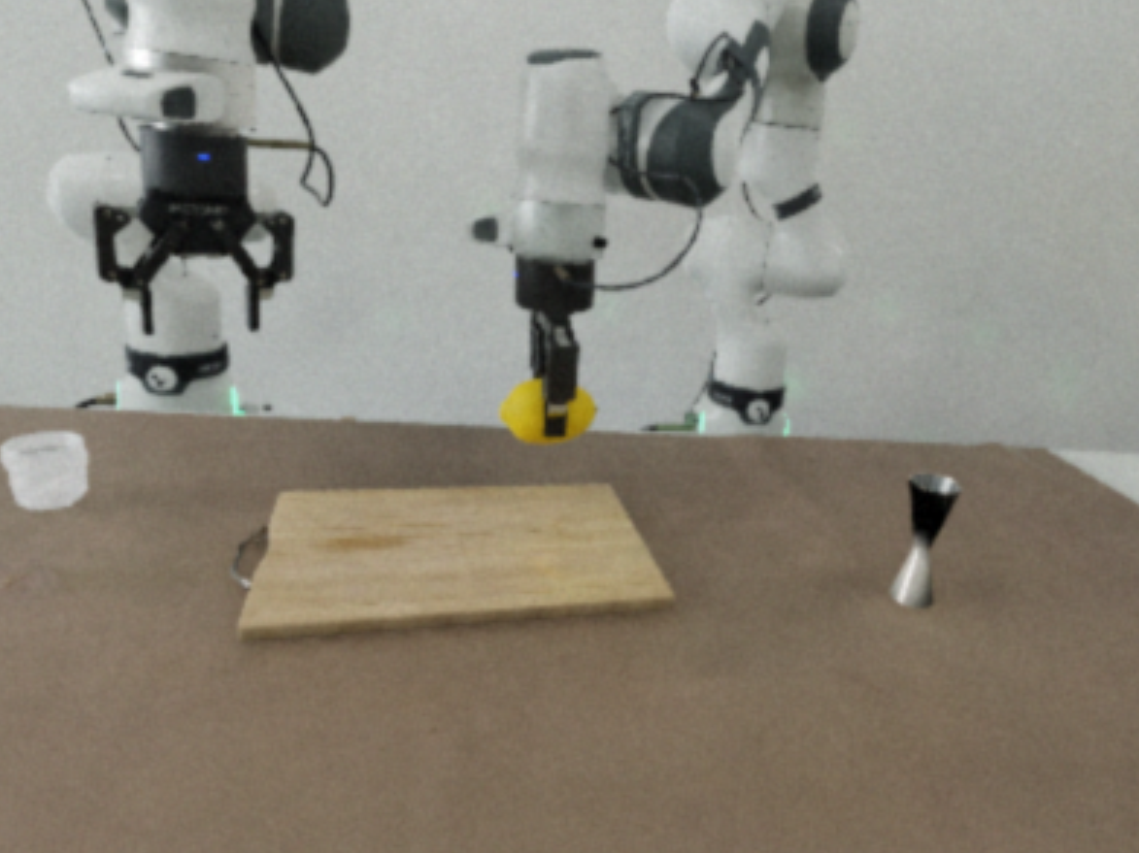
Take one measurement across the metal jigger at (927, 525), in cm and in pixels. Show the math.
Physical size ≈ 12.2 cm
Endpoints: (915, 608), (936, 475)
Size in the image = sqrt((936 - 915)^2 + (608 - 475)^2) = 135 px
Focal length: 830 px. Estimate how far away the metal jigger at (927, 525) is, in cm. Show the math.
Depth = focal length * physical size / size in the image = 830 * 12.2 / 135 = 75.0 cm
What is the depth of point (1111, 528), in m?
0.998
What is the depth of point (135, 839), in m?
0.433
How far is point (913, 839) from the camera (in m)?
0.492
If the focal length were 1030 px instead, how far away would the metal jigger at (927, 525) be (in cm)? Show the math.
Depth = focal length * physical size / size in the image = 1030 * 12.2 / 135 = 93.1 cm
